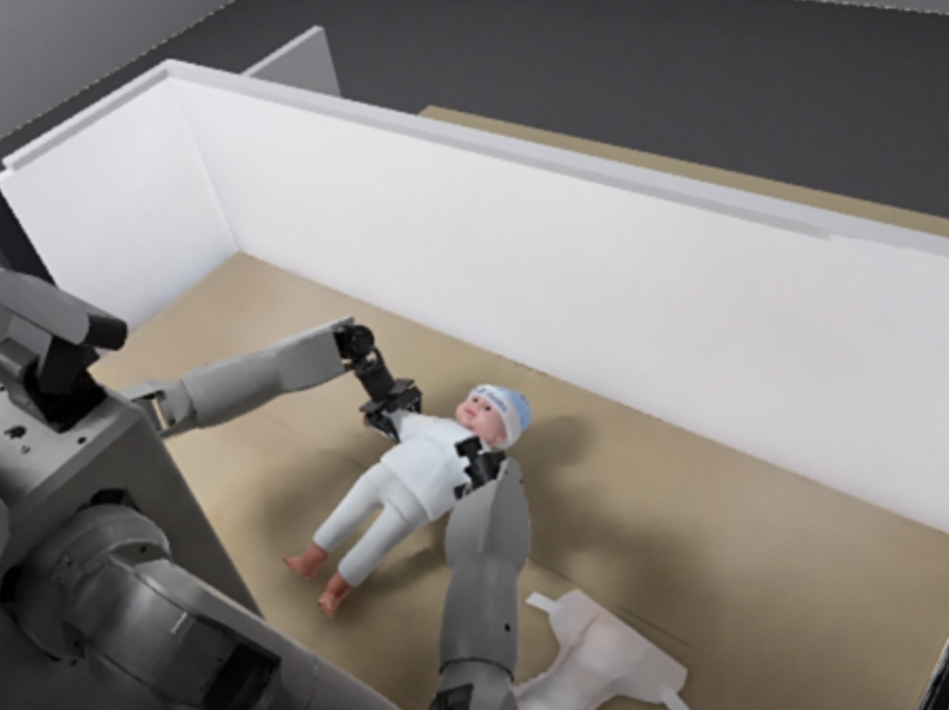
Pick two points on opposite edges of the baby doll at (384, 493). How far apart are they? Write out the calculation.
Physical size ≈ 47.7 cm
Endpoints: (306, 577), (487, 384)
Size in pixels = √((487 − 306)² + (577 − 384)²) = 265 px
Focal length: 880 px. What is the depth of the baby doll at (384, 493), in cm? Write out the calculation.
Distance = focal length × physical size ÷ size in pixels = 880 × 47.7 ÷ 265 = 158.4 cm
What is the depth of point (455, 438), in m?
1.562
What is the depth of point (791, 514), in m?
1.518
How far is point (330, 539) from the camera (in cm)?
156.8
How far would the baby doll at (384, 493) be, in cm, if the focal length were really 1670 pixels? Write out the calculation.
Distance = focal length × physical size ÷ size in pixels = 1670 × 47.7 ÷ 265 = 300.6 cm
